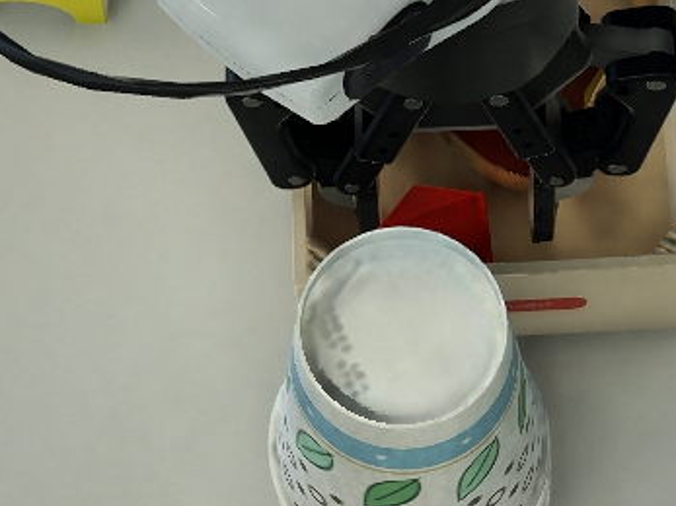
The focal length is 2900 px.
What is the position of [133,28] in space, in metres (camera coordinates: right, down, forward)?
(-0.073, -0.080, 1.032)

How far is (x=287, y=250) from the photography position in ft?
3.283

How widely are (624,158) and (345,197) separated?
0.301 ft

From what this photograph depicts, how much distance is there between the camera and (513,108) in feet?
2.865

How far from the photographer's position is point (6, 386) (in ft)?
3.242

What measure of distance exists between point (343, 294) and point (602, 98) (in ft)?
0.463

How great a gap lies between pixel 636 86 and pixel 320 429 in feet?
0.478

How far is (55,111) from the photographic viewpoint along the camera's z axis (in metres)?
1.023

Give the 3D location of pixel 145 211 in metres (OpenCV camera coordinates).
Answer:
(-0.067, -0.015, 1.008)

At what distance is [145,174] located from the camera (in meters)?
1.013

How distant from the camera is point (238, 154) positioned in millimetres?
1014

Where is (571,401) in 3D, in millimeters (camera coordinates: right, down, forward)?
(79, 50, 978)

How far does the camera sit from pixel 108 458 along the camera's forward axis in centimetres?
97.8

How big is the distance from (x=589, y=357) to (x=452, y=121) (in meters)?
0.129

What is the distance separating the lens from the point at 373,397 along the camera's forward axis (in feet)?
2.655

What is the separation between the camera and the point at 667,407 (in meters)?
0.975
